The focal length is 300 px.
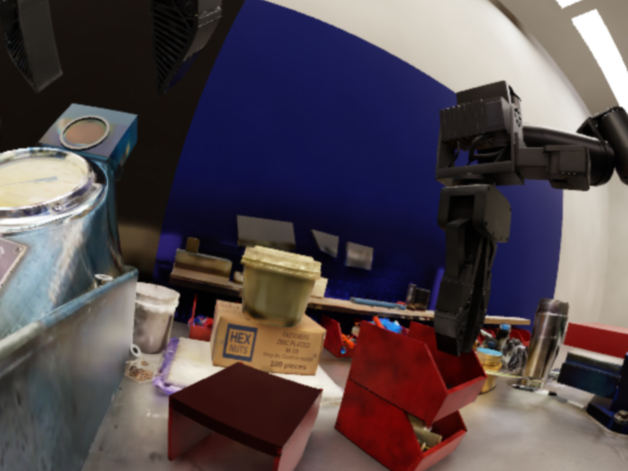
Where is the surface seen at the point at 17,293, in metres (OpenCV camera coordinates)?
(-0.190, 0.036, 0.118)

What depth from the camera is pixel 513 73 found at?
1146 millimetres

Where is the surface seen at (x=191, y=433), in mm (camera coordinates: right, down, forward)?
(-116, 185, 218)

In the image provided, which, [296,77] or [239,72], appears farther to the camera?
[296,77]

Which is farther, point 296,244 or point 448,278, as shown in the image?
point 296,244

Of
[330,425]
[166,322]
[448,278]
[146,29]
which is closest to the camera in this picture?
[448,278]

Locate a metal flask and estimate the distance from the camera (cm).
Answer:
[546,351], 47.6 cm

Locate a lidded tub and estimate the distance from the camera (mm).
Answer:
(279, 305), 411 mm

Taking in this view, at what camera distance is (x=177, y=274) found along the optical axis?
54.4cm

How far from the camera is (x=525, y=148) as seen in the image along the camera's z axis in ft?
0.749

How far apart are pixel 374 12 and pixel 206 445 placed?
3.962ft

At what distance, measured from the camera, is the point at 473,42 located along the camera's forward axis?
3.364 feet

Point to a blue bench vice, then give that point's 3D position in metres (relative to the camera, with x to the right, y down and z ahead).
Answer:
(603, 374), at (0.565, 0.270, 0.328)

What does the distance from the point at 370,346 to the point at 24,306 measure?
31.9 centimetres

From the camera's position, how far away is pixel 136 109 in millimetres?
563

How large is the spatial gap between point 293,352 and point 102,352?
0.291 m

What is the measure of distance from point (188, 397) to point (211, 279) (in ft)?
1.260

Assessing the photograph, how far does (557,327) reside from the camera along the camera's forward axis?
0.473 meters

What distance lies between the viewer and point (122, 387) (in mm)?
276

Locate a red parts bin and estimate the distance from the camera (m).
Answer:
(403, 376), 0.260 m

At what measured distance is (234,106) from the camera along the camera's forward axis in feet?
2.126
